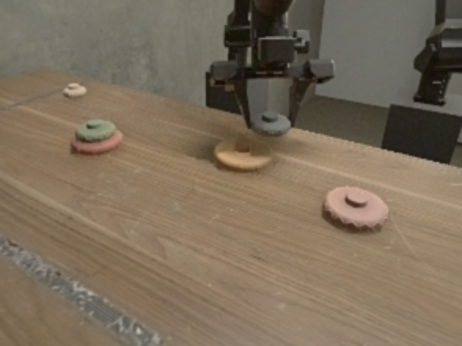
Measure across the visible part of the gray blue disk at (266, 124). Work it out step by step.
Physical size ≈ 5.9 cm
Endpoints: (251, 124), (290, 124)
Size in pixels = 290 − 251 = 39 px
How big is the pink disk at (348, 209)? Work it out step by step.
Physical size ≈ 7.7 cm
Endpoints: (323, 209), (388, 209)
Size in pixels = 388 − 323 = 65 px
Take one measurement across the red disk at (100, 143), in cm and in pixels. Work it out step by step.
Physical size ≈ 8.4 cm
Endpoints: (70, 147), (122, 141)
Size in pixels = √((122 − 70)² + (147 − 141)²) = 52 px
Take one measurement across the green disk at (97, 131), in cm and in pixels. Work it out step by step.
Physical size ≈ 6.6 cm
Endpoints: (75, 131), (115, 131)
Size in pixels = 115 − 75 = 40 px
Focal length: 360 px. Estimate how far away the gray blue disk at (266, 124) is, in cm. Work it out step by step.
Depth = focal length × physical size ÷ size in pixels = 360 × 5.9 ÷ 39 = 54.5 cm
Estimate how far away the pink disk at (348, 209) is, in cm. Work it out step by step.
Depth = focal length × physical size ÷ size in pixels = 360 × 7.7 ÷ 65 = 42.6 cm
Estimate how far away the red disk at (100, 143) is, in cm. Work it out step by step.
Depth = focal length × physical size ÷ size in pixels = 360 × 8.4 ÷ 52 = 58.2 cm
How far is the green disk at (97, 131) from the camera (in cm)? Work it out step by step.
Depth = focal length × physical size ÷ size in pixels = 360 × 6.6 ÷ 40 = 59.4 cm
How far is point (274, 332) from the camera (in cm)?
30.9
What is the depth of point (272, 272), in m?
0.37
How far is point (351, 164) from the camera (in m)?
0.56
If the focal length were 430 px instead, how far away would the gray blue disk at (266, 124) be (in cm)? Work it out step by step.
Depth = focal length × physical size ÷ size in pixels = 430 × 5.9 ÷ 39 = 65.1 cm
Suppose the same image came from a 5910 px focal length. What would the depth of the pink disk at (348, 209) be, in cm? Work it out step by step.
Depth = focal length × physical size ÷ size in pixels = 5910 × 7.7 ÷ 65 = 700.1 cm
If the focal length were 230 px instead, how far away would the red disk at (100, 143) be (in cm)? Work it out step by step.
Depth = focal length × physical size ÷ size in pixels = 230 × 8.4 ÷ 52 = 37.2 cm
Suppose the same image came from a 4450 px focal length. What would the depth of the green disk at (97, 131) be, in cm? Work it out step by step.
Depth = focal length × physical size ÷ size in pixels = 4450 × 6.6 ÷ 40 = 734.2 cm
